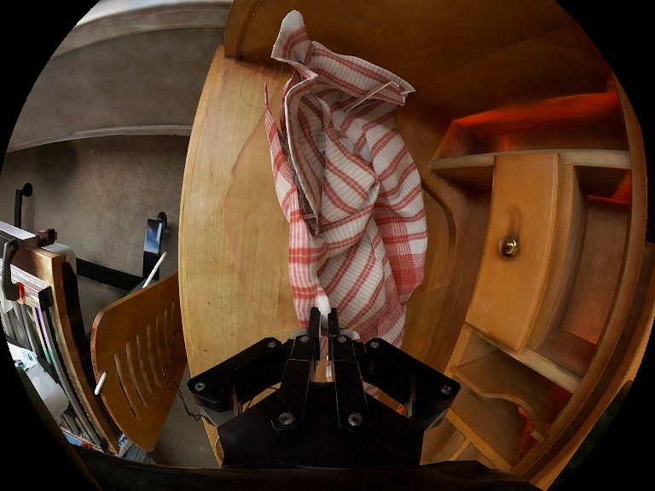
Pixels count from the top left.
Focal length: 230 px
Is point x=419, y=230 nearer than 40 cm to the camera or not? yes
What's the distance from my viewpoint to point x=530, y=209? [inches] 6.5 in
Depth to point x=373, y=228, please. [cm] 29.7 cm
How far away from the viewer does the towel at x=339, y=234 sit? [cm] 23.5 cm
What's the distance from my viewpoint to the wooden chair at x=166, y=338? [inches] 17.9 in
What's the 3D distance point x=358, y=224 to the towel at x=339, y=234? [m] 0.022 m
